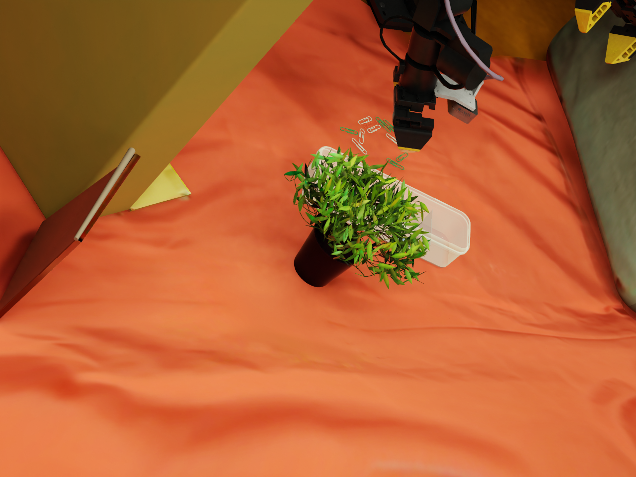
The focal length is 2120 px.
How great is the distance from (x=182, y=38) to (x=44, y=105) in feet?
0.96

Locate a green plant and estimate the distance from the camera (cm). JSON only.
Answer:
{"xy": [328, 234], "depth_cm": 316.7}

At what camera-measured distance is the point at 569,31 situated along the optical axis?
3.81 m

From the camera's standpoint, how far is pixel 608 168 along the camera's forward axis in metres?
3.64

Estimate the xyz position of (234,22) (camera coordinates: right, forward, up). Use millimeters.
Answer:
(-106, 2697, 276)

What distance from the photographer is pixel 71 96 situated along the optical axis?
290.2cm

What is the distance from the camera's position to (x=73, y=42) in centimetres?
288.1

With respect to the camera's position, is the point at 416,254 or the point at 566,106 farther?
the point at 566,106

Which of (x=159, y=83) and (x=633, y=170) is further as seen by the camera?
(x=633, y=170)

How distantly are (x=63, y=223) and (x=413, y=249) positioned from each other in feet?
1.75

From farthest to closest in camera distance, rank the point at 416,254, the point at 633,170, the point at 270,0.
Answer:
the point at 633,170 > the point at 416,254 > the point at 270,0

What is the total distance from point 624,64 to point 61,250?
133.8cm

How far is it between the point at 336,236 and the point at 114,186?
16.67 inches

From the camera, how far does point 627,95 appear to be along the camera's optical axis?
364.7 centimetres

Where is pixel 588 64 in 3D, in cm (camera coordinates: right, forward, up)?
(47.9, 374.8, 30.8)

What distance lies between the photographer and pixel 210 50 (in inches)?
107.62

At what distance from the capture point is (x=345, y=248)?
316.9 cm

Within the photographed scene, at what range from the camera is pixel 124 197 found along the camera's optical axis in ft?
9.93
